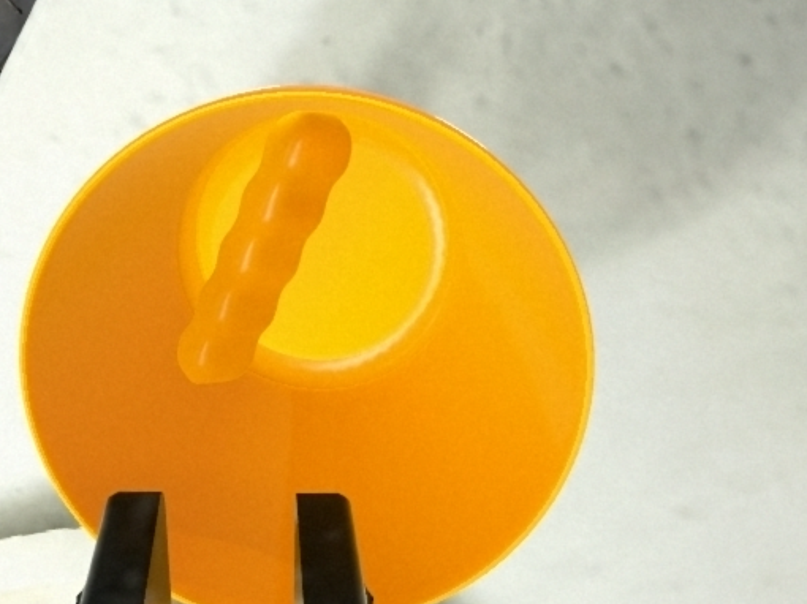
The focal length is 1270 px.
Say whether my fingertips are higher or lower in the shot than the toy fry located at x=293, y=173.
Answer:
Lower
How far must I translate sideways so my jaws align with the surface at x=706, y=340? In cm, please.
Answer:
Right 9.0 centimeters
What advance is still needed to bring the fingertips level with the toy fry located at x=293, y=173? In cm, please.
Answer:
5.9 centimeters
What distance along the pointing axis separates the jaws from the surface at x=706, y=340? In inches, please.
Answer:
3.9 inches
